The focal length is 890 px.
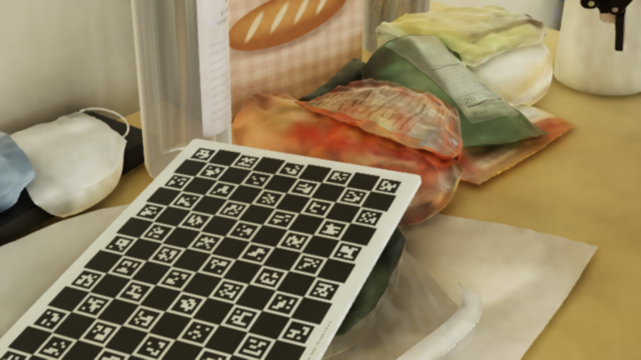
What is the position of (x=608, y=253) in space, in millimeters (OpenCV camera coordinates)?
(225, 58, 693)

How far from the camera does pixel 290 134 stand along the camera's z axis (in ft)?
2.572

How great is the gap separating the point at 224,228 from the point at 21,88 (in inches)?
11.44

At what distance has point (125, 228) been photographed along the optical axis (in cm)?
64.9

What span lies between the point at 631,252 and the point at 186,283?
34.9cm

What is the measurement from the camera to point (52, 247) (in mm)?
667

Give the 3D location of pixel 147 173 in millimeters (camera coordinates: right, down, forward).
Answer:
(-155, -6, 798)

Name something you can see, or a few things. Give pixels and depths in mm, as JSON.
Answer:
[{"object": "snack bag", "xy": [376, 112], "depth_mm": 783}, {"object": "white face mask", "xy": [68, 173], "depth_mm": 724}, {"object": "green packet", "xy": [496, 117], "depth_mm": 863}]

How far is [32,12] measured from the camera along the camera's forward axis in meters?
0.793

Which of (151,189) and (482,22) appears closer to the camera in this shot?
(151,189)

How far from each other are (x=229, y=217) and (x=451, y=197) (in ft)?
0.708

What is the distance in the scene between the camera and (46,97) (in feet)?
2.735

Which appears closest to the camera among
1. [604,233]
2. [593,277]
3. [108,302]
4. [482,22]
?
[108,302]

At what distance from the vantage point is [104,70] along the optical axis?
2.883ft

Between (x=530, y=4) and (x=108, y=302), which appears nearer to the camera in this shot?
(x=108, y=302)

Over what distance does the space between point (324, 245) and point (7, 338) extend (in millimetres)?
214

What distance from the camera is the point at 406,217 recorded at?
0.714 m

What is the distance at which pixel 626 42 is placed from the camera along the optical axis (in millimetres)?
945
